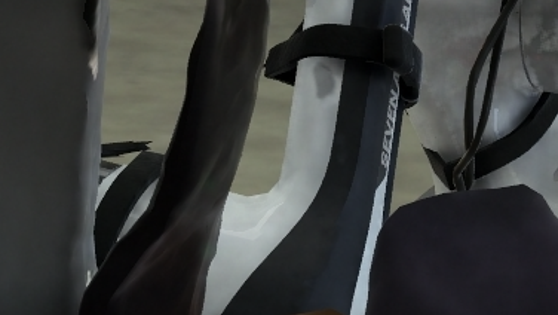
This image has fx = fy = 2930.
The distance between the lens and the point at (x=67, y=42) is 63.5 cm.
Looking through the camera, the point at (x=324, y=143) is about 109.2 cm away.
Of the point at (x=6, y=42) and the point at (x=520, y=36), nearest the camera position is the point at (x=6, y=42).
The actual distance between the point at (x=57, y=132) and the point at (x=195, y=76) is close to 5.3 cm.
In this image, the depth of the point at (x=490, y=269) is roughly 63.3 cm.
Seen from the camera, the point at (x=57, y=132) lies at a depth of 64.8 cm.
